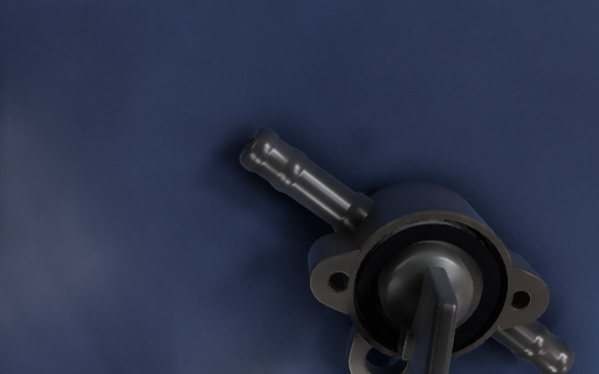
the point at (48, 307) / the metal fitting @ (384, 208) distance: 2.1 inches.
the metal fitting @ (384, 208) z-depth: 2.8 inches.
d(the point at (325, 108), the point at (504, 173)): 1.1 inches.
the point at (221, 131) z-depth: 3.0 inches.
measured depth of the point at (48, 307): 3.3 inches.
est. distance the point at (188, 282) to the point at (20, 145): 1.2 inches.
